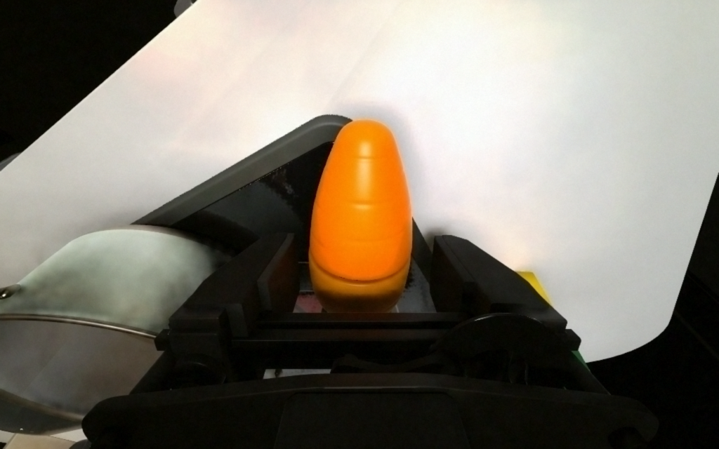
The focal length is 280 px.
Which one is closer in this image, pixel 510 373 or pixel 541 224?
pixel 510 373

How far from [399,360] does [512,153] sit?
84 millimetres

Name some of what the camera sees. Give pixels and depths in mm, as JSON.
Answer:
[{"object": "toy carrot", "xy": [361, 232], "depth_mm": 80}]

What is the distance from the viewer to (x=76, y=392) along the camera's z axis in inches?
5.60

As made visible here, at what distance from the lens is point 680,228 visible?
12.6 cm

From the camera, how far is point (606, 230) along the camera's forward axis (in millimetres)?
127

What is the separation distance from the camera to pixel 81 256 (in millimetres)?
101

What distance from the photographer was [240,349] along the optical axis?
65 mm

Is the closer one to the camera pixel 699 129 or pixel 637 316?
pixel 699 129

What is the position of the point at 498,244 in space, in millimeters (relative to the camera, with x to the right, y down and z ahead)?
(67, 10, 134)

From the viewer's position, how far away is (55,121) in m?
0.662

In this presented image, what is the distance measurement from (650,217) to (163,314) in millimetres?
197

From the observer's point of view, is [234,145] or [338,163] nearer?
[338,163]

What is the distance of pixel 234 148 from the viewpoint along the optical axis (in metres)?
0.104

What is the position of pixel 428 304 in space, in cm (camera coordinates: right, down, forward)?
(4.0, 4.6, 16.0)

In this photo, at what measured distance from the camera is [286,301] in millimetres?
89

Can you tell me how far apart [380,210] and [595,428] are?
6.1cm

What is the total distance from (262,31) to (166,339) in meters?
0.086
